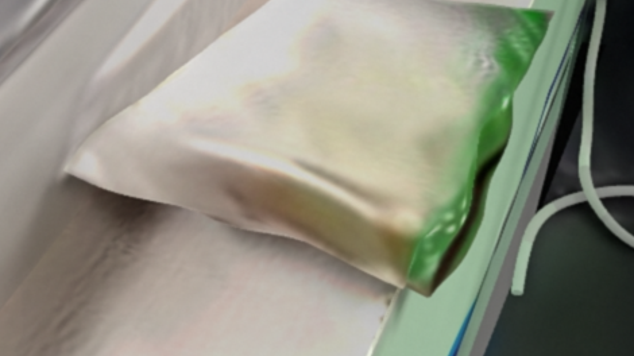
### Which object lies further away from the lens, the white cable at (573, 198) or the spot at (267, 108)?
white cable at (573, 198)

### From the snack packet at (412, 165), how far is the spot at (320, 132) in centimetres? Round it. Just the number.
3

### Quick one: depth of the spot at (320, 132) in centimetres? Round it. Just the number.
31

